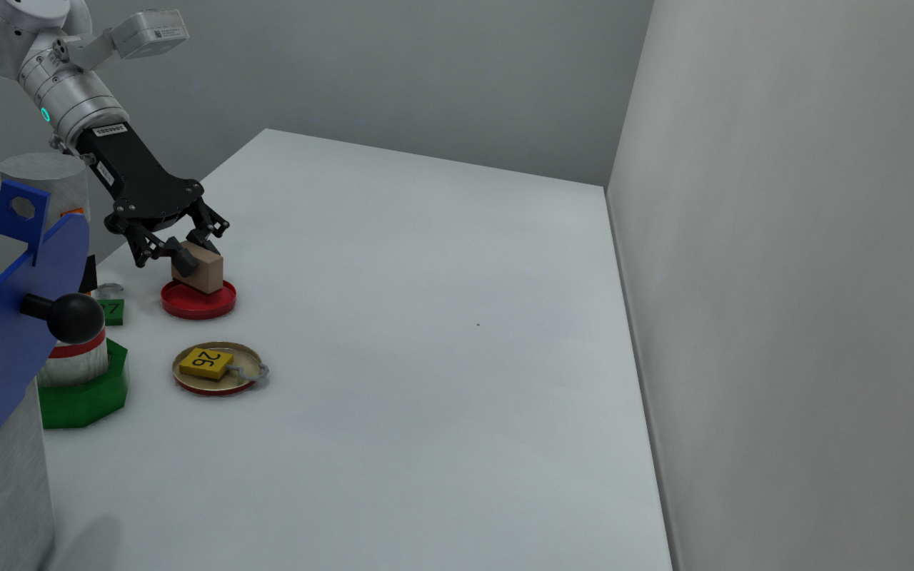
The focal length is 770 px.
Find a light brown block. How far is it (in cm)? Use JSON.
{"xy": [205, 278], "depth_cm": 65.2}
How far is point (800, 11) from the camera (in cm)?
45.5
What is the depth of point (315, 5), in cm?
105.3
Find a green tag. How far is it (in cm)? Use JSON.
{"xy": [115, 315], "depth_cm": 63.1}
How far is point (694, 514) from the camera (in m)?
0.48
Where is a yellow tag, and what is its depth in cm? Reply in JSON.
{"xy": [195, 366], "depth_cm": 58.2}
